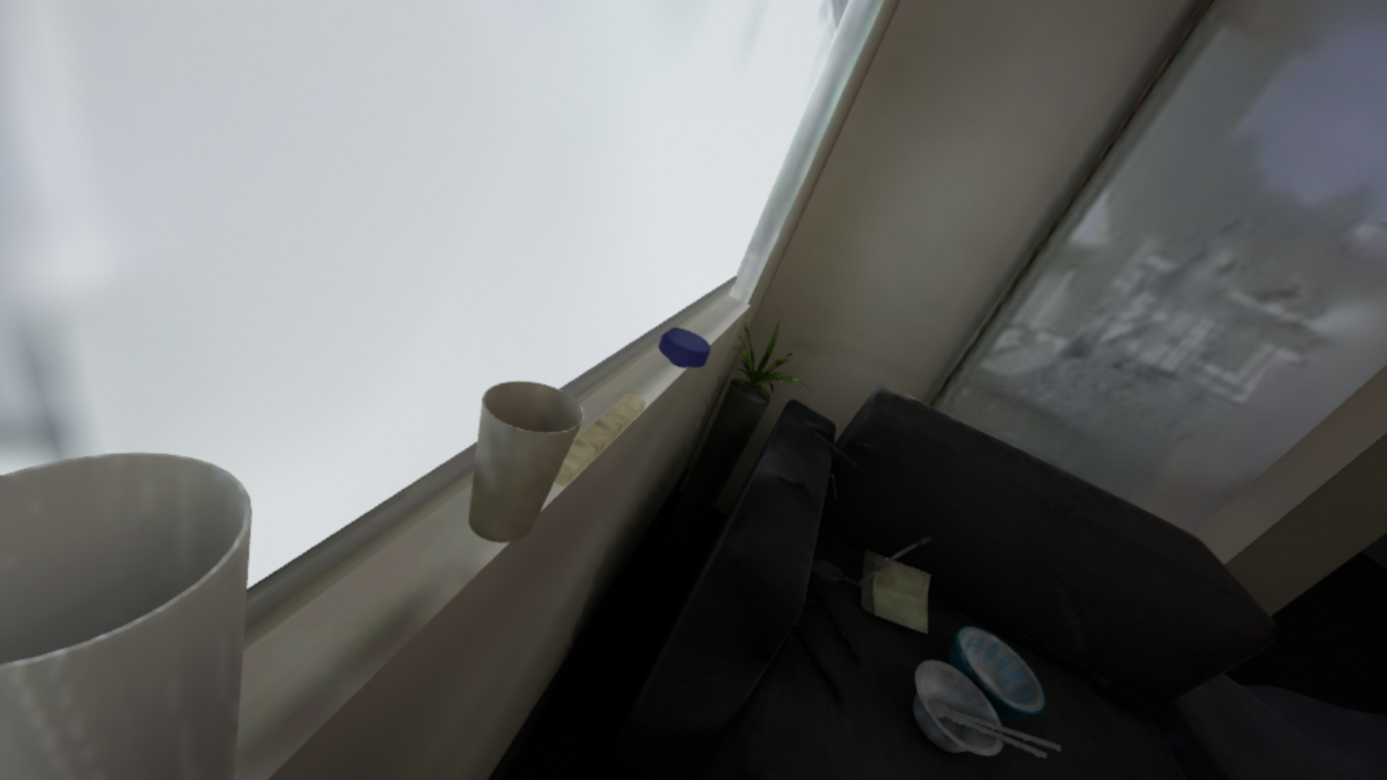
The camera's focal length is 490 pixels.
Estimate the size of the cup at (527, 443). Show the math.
Physical span ≈ 12.2 cm
Opposite edges: (517, 540), (535, 381)
Span in pixels = √((535 - 517)² + (540 - 381)²) = 160 px
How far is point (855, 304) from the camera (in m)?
1.47
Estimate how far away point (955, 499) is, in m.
1.09
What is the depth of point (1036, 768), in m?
0.87
